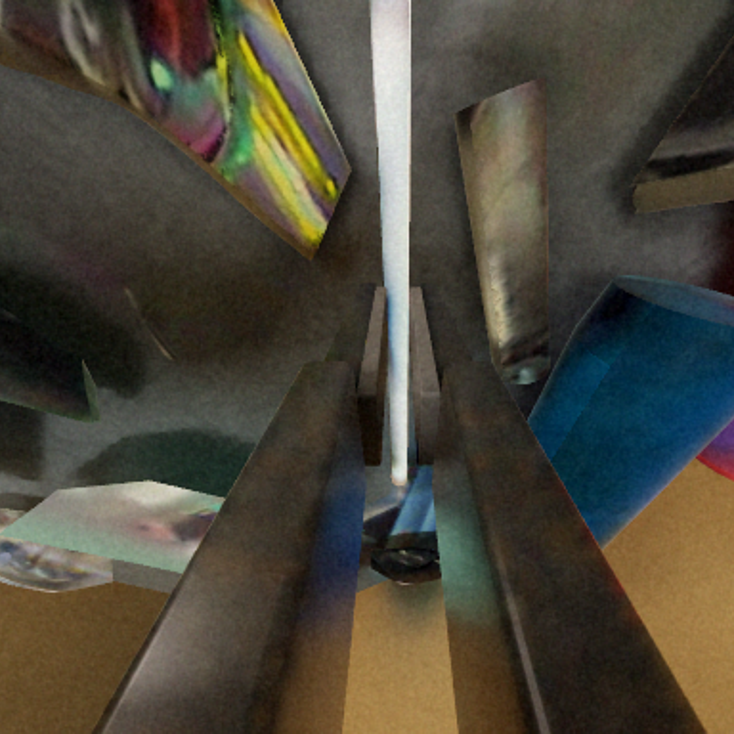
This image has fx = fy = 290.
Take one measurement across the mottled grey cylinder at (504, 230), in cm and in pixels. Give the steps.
Physical size ≈ 3.3 cm
Endpoints: (472, 231), (548, 230)
Size in the image = sqrt((548 - 472)^2 + (231 - 230)^2) = 76 px
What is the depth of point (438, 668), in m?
0.373
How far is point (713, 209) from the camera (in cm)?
15.7
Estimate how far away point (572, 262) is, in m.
0.173
